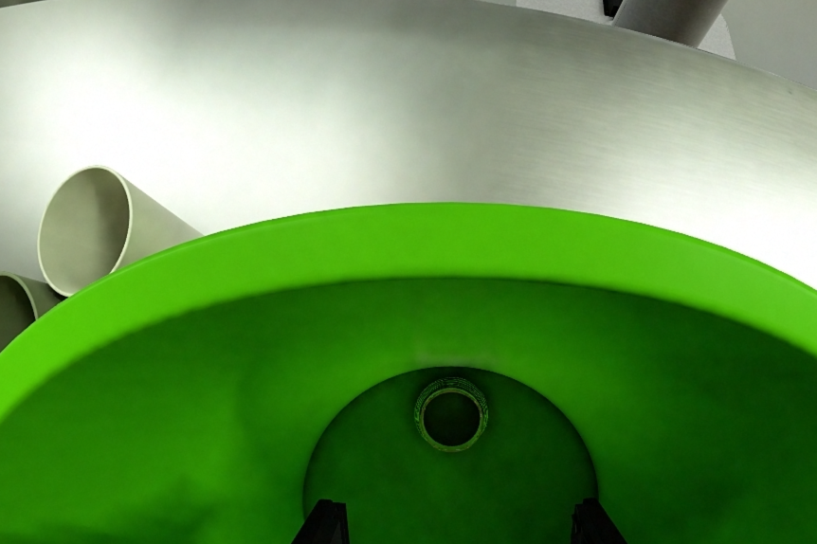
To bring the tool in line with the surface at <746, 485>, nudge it right.
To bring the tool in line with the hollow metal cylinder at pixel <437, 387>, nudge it left.
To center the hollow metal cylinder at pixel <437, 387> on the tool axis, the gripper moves 1.2 cm left and 3.5 cm down.
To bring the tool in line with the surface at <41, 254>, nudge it left.
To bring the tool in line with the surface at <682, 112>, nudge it right.
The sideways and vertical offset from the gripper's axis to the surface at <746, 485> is 10.5 cm right and 1.5 cm down.
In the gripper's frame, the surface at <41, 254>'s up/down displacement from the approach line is 6.4 cm up.
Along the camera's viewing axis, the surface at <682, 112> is 43.5 cm out.
